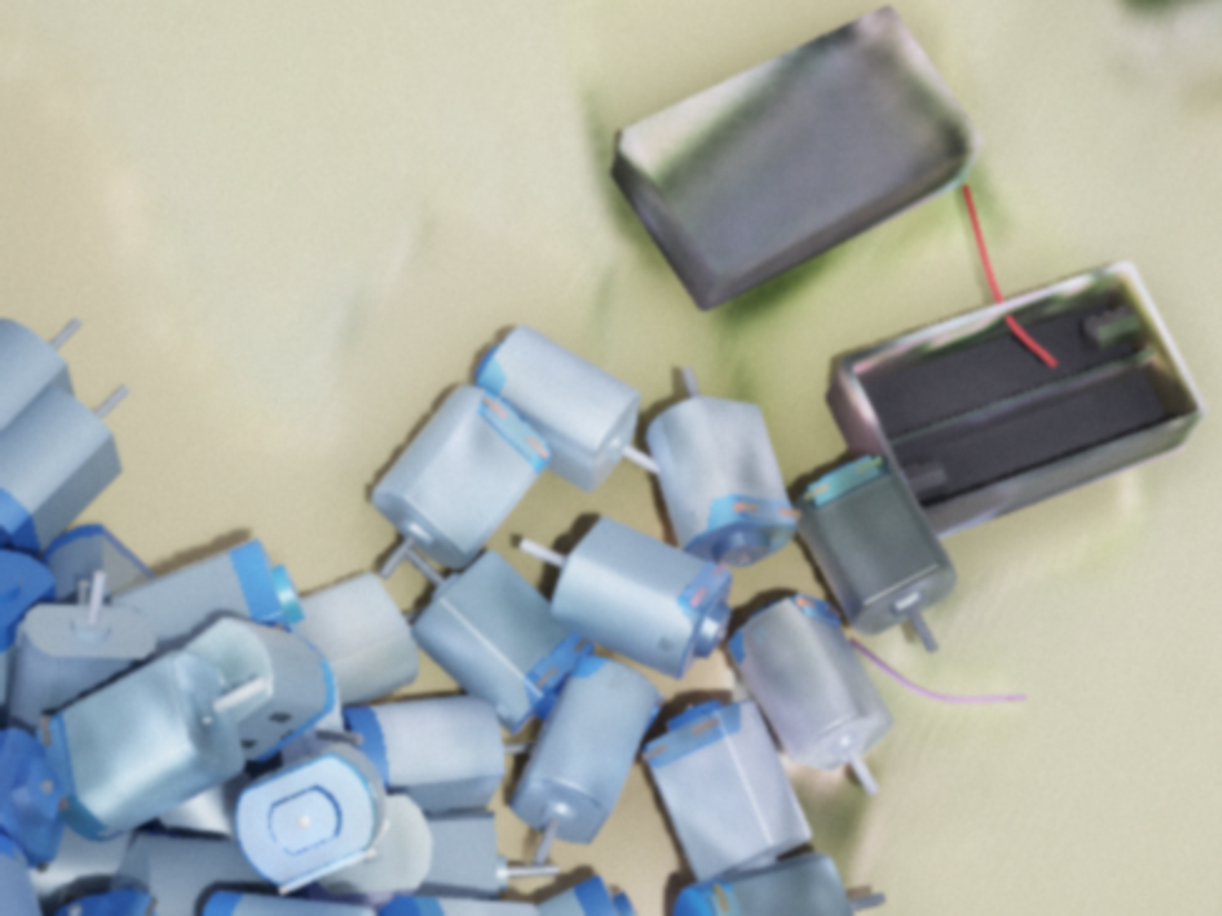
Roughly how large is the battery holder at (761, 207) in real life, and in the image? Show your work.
True size ≈ 6.0 cm
Edge pixels: (645, 230), (943, 81)
Apparent size = √((943 − 645)² + (230 − 81)²) = 333 px
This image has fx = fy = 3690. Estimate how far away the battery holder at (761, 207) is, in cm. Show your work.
Distance = focal length × true size ÷ apparent size = 3690 × 6.0 ÷ 333 = 66.5 cm
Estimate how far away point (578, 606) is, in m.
0.589
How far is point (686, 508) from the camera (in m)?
0.604
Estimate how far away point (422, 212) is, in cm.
65.0
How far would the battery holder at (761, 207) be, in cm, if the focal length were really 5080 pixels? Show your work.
Distance = focal length × true size ÷ apparent size = 5080 × 6.0 ÷ 333 = 91.5 cm
